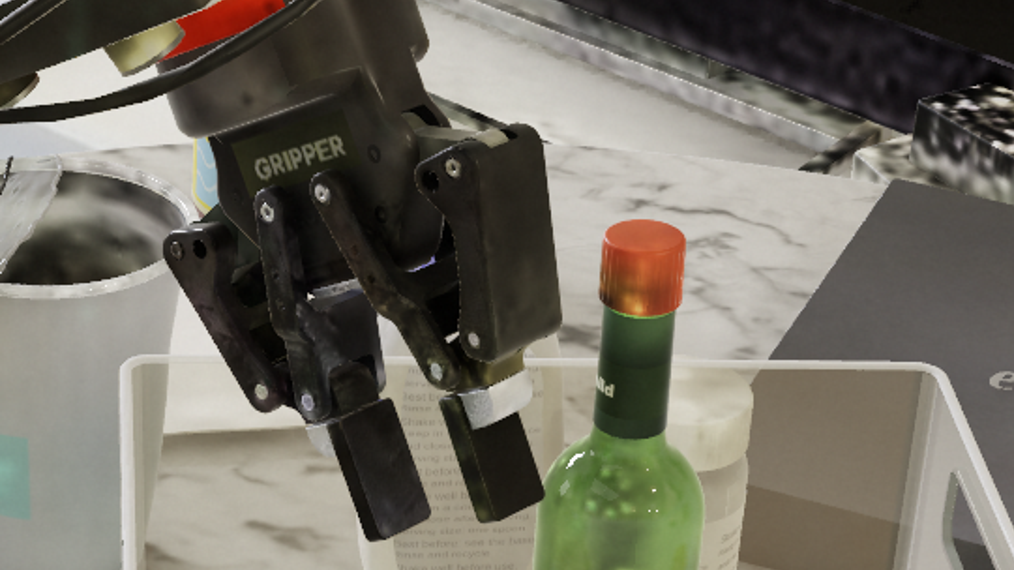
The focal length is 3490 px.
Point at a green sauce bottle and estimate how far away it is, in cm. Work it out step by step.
Pixel: (596, 552)
Edge pixels: (555, 459), (695, 469)
Size in pixels = sqrt((695 - 555)**2 + (469 - 459)**2) = 140 px
Physical size ~ 4.2 cm
Depth = focal length * physical size / size in pixels = 3490 * 4.2 / 140 = 104.7 cm
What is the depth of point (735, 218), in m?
1.452
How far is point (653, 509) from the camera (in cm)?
103.1
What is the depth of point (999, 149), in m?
1.695
